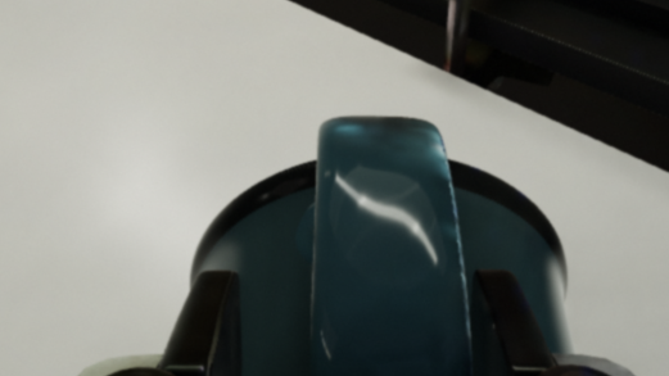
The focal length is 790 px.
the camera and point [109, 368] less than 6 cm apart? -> no
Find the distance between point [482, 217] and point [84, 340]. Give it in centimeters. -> 16.3
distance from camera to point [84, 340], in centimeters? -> 27.9
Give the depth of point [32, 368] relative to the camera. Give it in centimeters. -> 27.0
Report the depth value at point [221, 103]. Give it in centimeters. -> 39.2
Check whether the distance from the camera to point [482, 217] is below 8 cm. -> no
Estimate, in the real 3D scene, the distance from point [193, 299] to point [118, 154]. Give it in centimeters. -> 24.8
